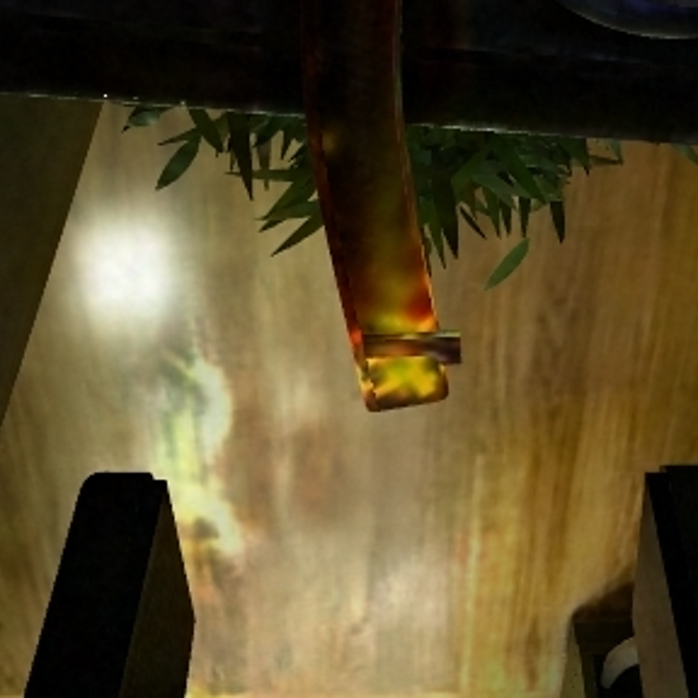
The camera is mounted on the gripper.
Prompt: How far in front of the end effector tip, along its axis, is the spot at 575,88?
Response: 3 centimetres more.

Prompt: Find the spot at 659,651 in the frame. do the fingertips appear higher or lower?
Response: The fingertips are higher in the frame.

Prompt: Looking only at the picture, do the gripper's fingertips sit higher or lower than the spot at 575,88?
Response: In the picture, the gripper's fingertips appear lower than the spot at 575,88.

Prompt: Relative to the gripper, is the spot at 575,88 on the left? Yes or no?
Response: No.

